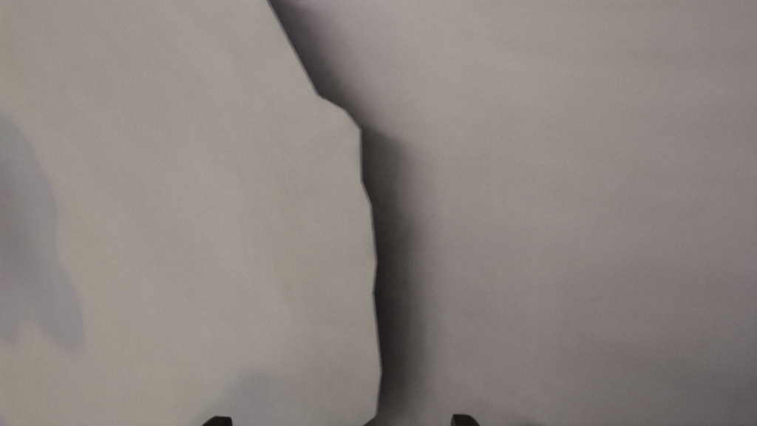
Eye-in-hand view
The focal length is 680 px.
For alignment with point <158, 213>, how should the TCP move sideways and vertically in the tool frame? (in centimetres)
left 4.4; up 1.7
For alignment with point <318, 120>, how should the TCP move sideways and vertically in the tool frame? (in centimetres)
left 0.5; up 4.5
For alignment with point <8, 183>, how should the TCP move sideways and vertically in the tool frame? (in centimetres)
left 10.0; up 0.8
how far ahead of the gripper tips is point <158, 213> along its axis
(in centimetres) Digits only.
5.1
